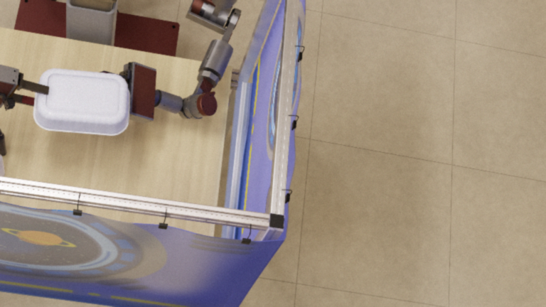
Query: So how far away from us is the spot at pixel (392, 216) in this picture? Measure in m.
Result: 3.70m.
Query: So how far away from us is the white storage box at (100, 100) in this picture? Measure in m.
Result: 2.41m.
Query: So how far away from us is the spot at pixel (211, 260) in this picture? Measure in m.
Result: 2.13m.
